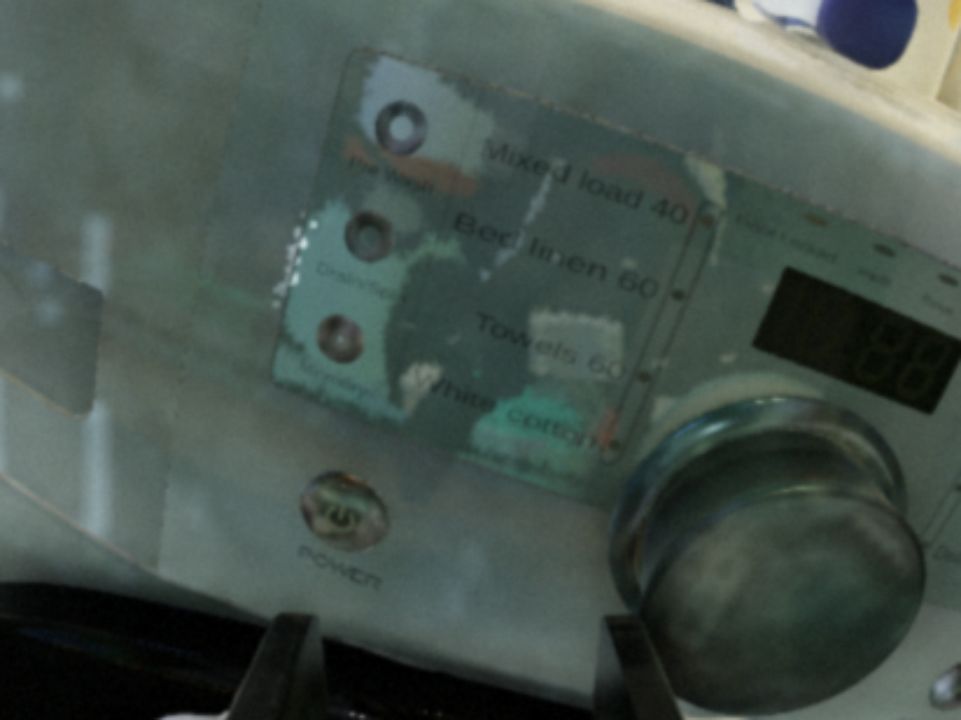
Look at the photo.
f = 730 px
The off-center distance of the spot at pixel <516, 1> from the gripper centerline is 1.0 centimeters to the right.
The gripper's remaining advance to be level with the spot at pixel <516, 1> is 0.8 centimeters.
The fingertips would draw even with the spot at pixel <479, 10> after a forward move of 1.0 centimeters.
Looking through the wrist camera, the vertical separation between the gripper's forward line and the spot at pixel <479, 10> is 10.6 centimeters up.
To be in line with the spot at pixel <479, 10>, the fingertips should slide 0.4 centimeters to the right.
